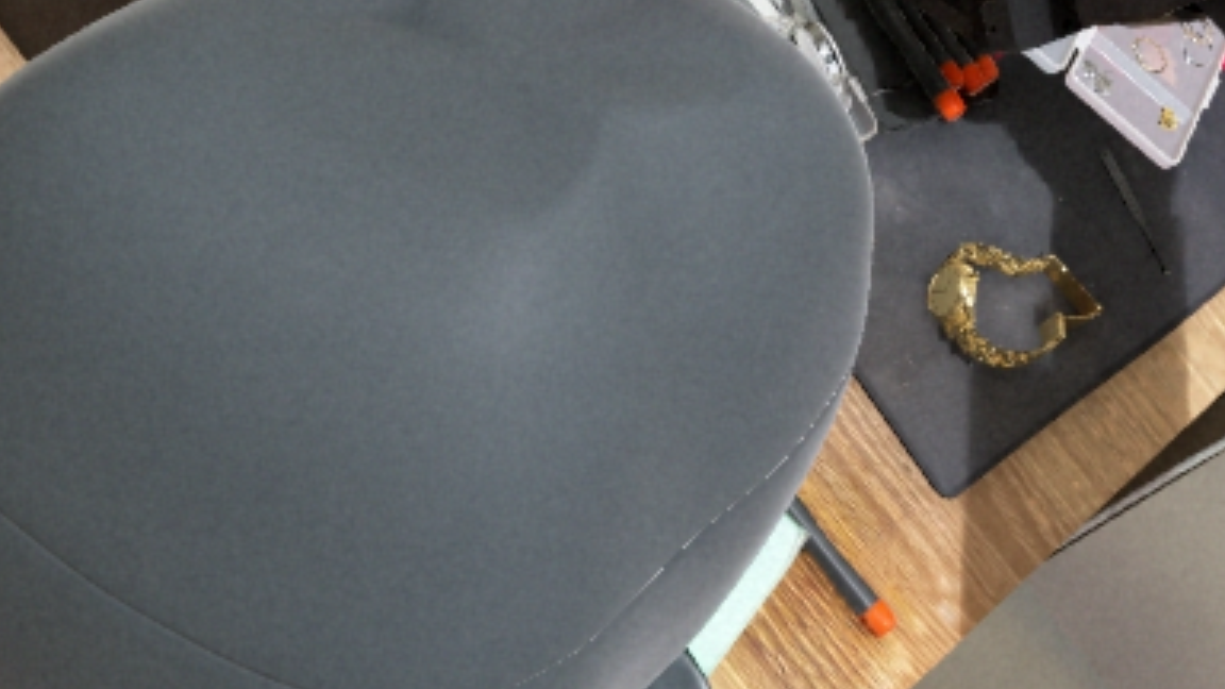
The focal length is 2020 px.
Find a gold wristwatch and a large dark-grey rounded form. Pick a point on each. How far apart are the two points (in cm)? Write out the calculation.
Gold wristwatch: pixel (961, 288), depth ~ 77.7 cm
Large dark-grey rounded form: pixel (349, 438), depth ~ 40.7 cm
Offset in the image plane ~ 14.0 cm
Depth offset = 77.7 - 40.7 = 37.0 cm
Straight-line distance = sqrt(offset in the image plane**2 + depth offset**2) = sqrt(14.0**2 + 37.0**2) = 39.6 cm
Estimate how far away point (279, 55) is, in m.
0.433
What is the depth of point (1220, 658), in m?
1.310
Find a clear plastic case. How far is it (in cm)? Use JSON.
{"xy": [1121, 110], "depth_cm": 90.9}
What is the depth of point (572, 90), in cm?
43.9
